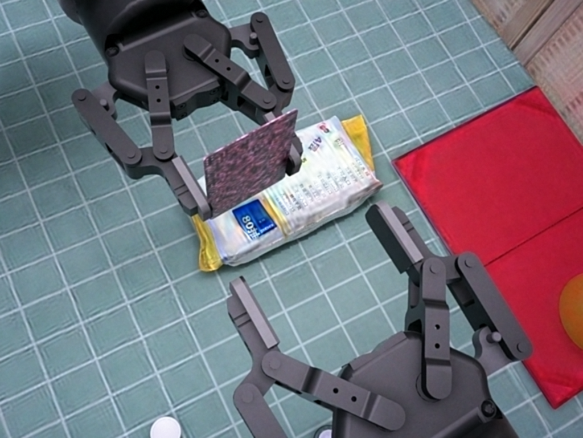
<question>Please report the distance between the lens and pixel (488, 104). No need to be exact. Tell me briefly.</question>
<answer>28 inches from the camera.</answer>
<question>Range to the pink card at (265, 156)? No need to be exact. Tell me briefly.</question>
<answer>Roughly 13 inches.</answer>
<question>Of pixel (423, 23) and pixel (62, 200), which lies nearer to the camera? Tell me briefly.</question>
<answer>Pixel (62, 200) is closer.</answer>
<question>If you stretched a string from the pink card at (265, 156) straight to pixel (488, 104), how long would it be? No need to be exact. Tell me briefly.</question>
<answer>The distance is about 19 inches.</answer>
<question>So how far away from us is pixel (55, 355) in this picture? No need to be exact. Tell me briefly.</question>
<answer>22 inches or so.</answer>
<question>Tell me the distance from the viewpoint to pixel (193, 182). No need to be exact. Tell me briefly.</question>
<answer>Looks like 13 inches.</answer>
<question>Which one's nearer, pixel (396, 296) or pixel (324, 35)? Tell me briefly.</question>
<answer>It looks like pixel (396, 296) is nearer.</answer>
